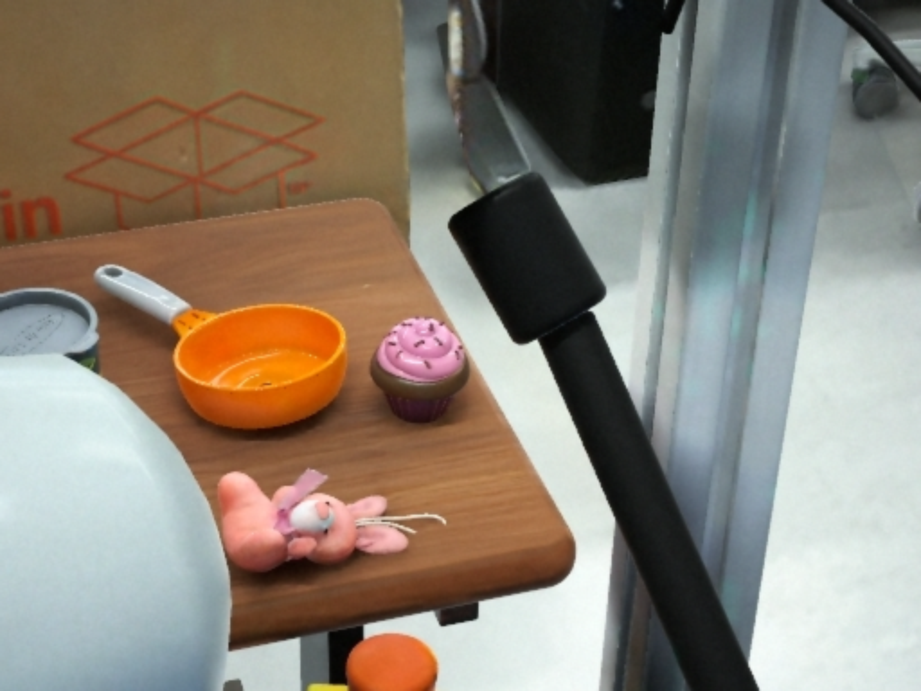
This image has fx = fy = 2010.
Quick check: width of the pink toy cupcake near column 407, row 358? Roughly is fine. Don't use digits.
five centimetres
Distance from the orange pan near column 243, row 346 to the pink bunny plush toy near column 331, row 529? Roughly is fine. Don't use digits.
eighteen centimetres
